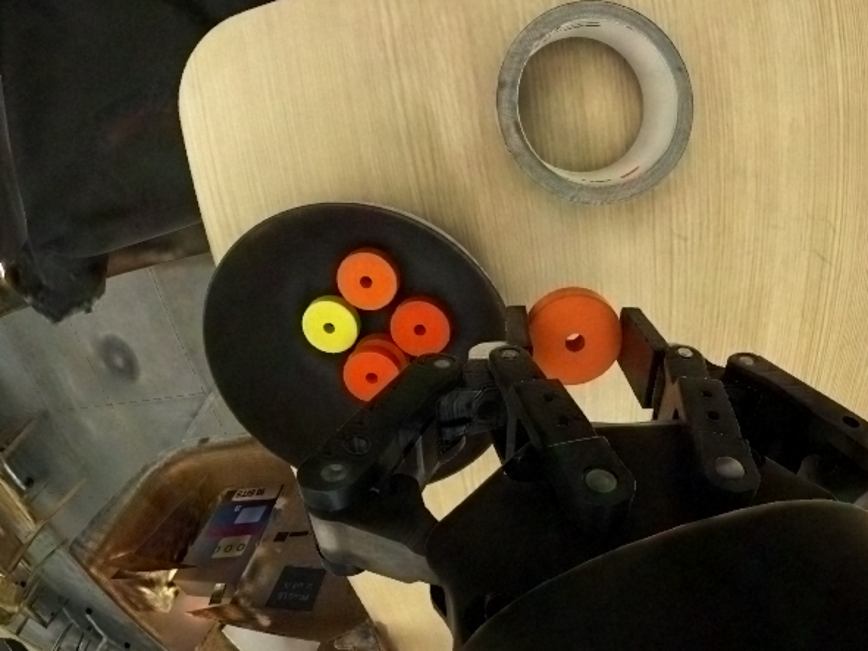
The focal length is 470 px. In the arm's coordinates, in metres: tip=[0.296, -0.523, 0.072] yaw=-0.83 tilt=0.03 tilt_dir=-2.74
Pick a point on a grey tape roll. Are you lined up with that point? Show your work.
Grey tape roll: pixel (649, 47)
Spot straight below the gripper: (541, 249)
Gap right in the picture ~ 0.043 m
Gap up in the picture ~ 0.112 m
Picture right, in the arm's axes = (cos(yaw), sin(yaw)) = (cos(-0.83), sin(-0.83)) = (0.675, -0.738)
Picture up, in the arm's axes = (-sin(yaw), cos(yaw)) = (0.738, 0.675)
Move = gap right * picture right + gap up * picture up = 0.043 * (0.675, -0.738) + 0.112 * (0.738, 0.675) = (0.112, 0.044) m
New position = tip + move = (0.296, -0.523) + (0.112, 0.044) = (0.408, -0.479) m
Distance to move = sqrt(0.112**2 + 0.044**2) = 0.120 m
Lined up (within 0.02 m)? 0.120 >= 0.02, so no
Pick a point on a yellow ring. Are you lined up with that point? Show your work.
Yellow ring: pixel (340, 343)
Spot straight below the gripper: (541, 249)
Gap right in the picture ~ -0.122 m
Gap up in the picture ~ -0.056 m
Picture right, in the arm's axes = (cos(yaw), sin(yaw)) = (cos(-0.83), sin(-0.83)) = (0.675, -0.738)
Picture up, in the arm's axes = (-sin(yaw), cos(yaw)) = (0.738, 0.675)
Move = gap right * picture right + gap up * picture up = -0.122 * (0.675, -0.738) + (-0.056) * (0.738, 0.675) = (-0.124, 0.052) m
New position = tip + move = (0.296, -0.523) + (-0.124, 0.052) = (0.172, -0.471) m
Distance to move = sqrt((-0.124)**2 + 0.052**2) = 0.134 m
Lined up (within 0.02 m)? 0.134 >= 0.02, so no
